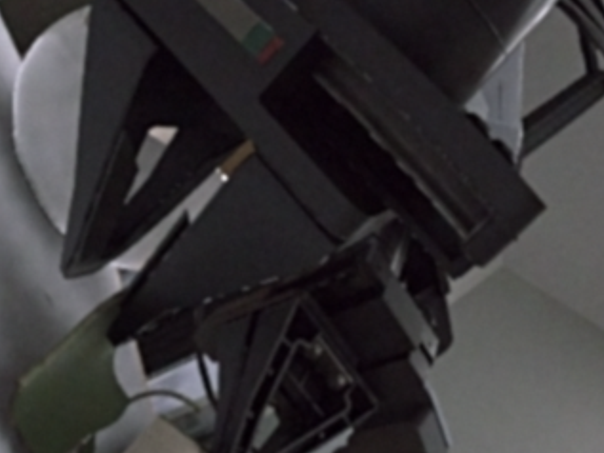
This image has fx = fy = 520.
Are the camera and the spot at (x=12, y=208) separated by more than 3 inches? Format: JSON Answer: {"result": true}
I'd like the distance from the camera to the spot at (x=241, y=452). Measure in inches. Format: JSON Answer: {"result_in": 7.1}
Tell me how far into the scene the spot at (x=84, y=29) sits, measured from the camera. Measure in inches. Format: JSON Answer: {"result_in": 7.4}
